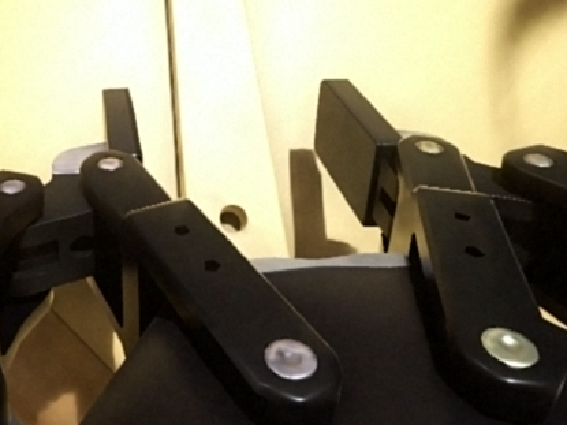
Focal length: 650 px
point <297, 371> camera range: 7.9 centimetres
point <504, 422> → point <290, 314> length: 2.5 centimetres
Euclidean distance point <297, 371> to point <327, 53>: 14.2 centimetres
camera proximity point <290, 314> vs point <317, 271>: Point <290, 314>
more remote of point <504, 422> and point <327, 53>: Point <327, 53>
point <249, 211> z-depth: 17.9 centimetres
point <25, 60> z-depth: 18.0 centimetres
